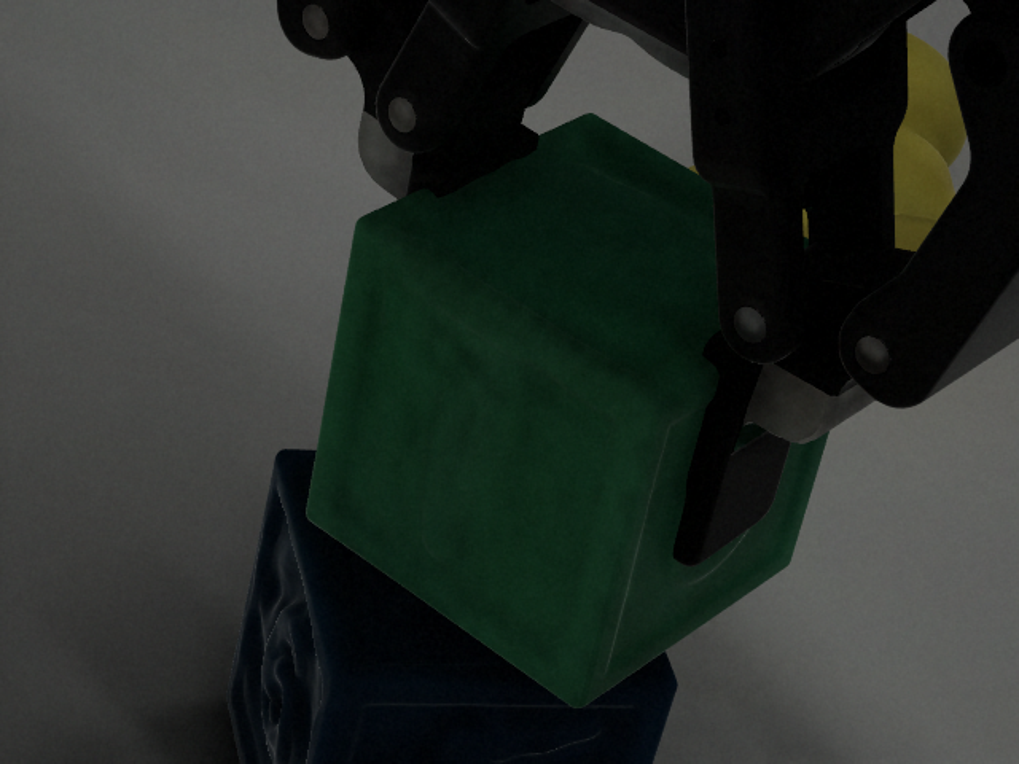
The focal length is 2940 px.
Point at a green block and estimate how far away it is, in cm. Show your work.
Pixel: (462, 476)
Endpoints: (430, 191), (656, 657)
Apparent size = √((656 - 430)² + (657 - 191)²) = 518 px
Real size ≈ 7.4 cm
Depth = focal length × real size / apparent size = 2940 × 7.4 / 518 = 42.0 cm
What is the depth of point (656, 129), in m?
0.682
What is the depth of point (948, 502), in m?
0.588
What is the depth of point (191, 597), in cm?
51.8
